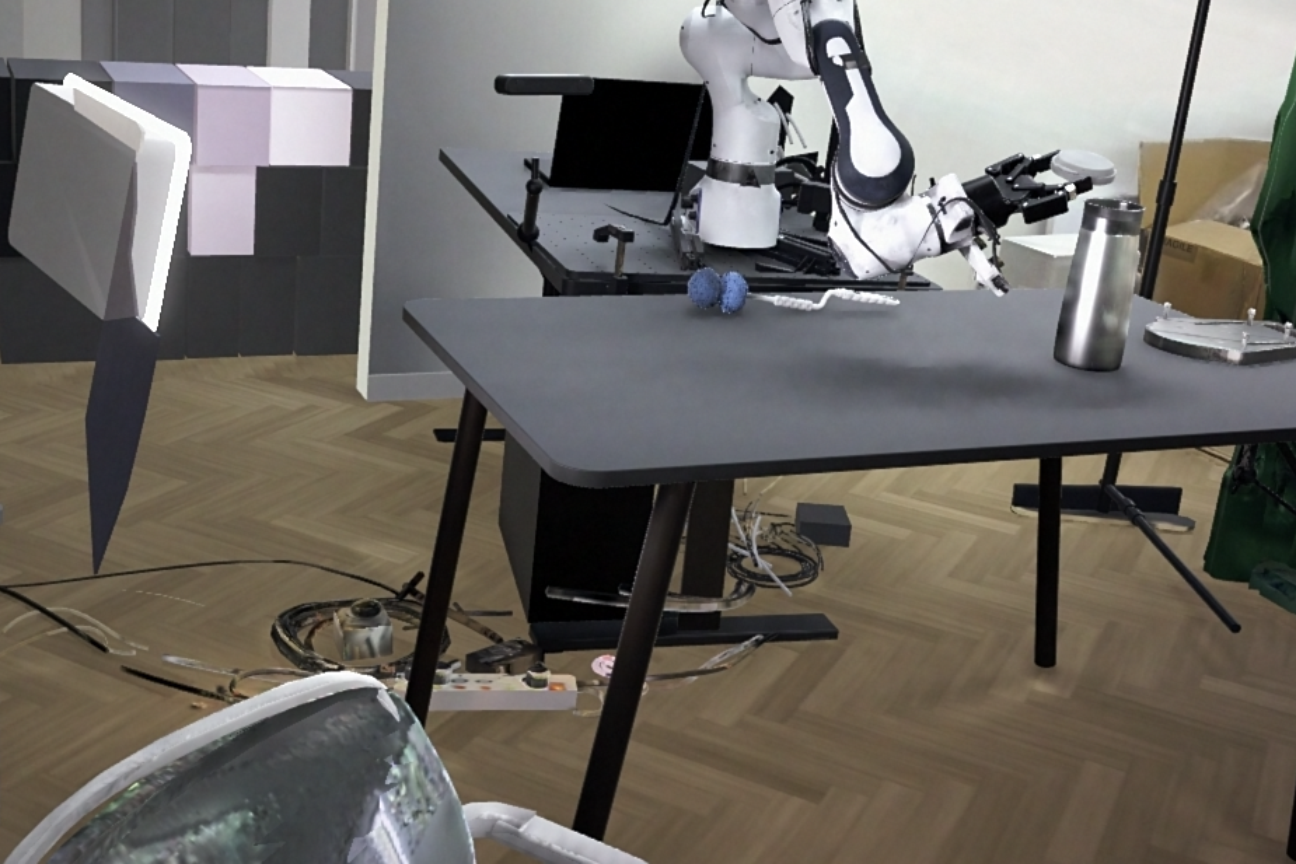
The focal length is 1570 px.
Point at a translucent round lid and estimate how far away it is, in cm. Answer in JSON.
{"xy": [1072, 170], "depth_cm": 209.7}
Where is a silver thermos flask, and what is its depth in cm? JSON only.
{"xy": [1104, 263], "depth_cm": 215.0}
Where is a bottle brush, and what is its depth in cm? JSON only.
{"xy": [706, 284], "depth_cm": 228.9}
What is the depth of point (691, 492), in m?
1.698
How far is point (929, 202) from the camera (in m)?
2.096
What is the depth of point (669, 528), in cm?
170.1
